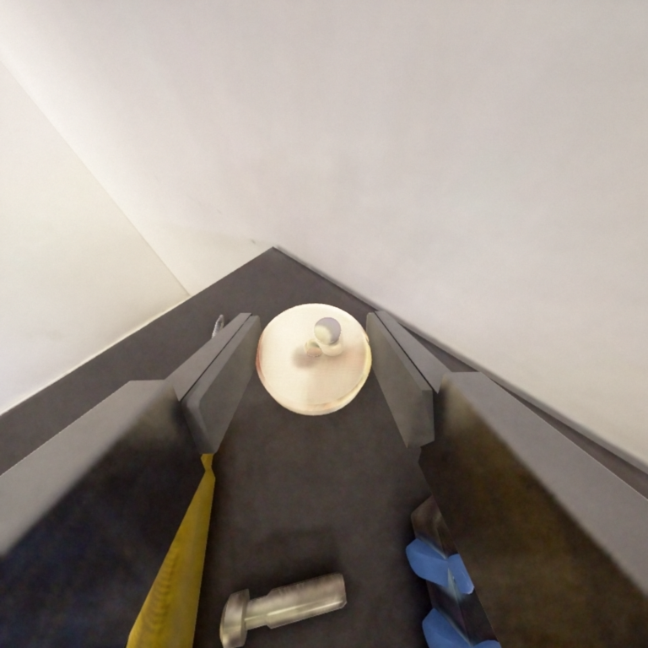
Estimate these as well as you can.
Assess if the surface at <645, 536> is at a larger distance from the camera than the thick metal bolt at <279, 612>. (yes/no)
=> No.
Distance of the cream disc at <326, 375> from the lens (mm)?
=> About 65 millimeters.
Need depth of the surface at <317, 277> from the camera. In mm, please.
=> About 155 millimeters.
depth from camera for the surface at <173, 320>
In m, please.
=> About 0.131 meters.
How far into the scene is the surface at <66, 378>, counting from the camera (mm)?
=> About 109 millimeters.
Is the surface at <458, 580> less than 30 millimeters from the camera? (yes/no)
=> No.
